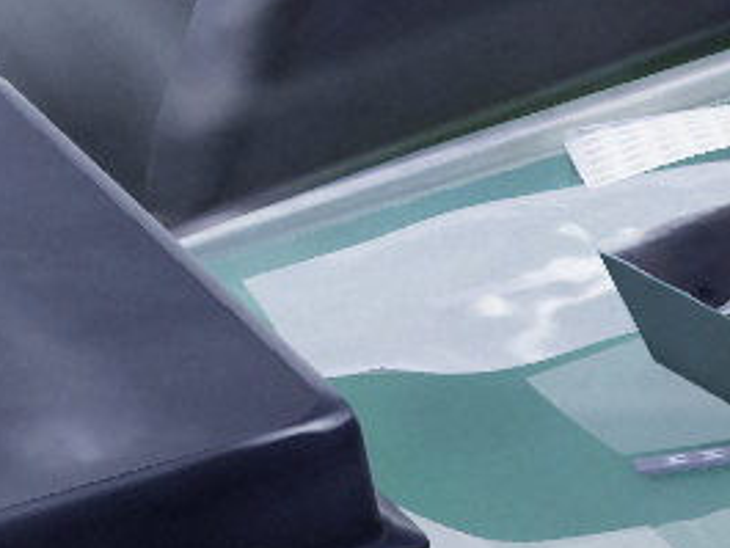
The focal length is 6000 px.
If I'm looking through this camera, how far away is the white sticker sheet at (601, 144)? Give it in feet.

Roughly 10.5 feet.

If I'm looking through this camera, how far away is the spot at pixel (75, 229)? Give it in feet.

Roughly 9.4 feet.

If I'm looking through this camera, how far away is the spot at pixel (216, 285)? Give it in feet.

Roughly 9.2 feet.

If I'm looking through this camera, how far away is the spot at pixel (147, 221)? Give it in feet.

Roughly 9.4 feet.

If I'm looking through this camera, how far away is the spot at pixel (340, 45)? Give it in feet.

Roughly 10.4 feet.

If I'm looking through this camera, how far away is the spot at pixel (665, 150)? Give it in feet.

Roughly 10.4 feet.

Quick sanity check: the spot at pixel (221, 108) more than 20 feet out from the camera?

No.

